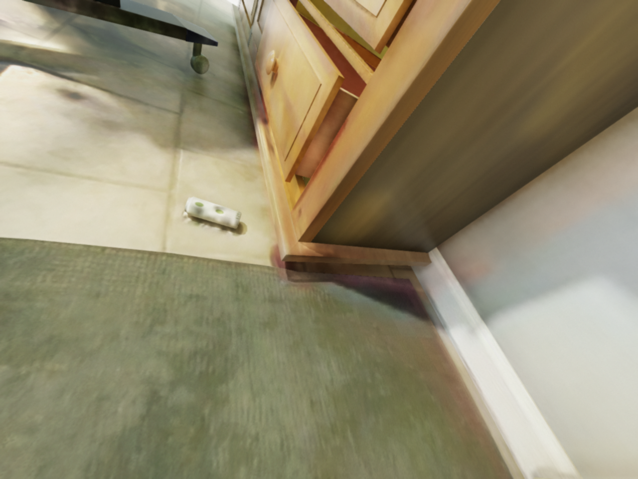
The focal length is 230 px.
pixel [205, 191] distance from viewpoint: 52.5 centimetres
pixel [456, 422]-pixel [147, 388] closer to camera: Pixel [147, 388]
pixel [537, 58] camera range: 27.3 centimetres
greater camera distance (pixel [173, 348], pixel [6, 63]): Pixel [6, 63]
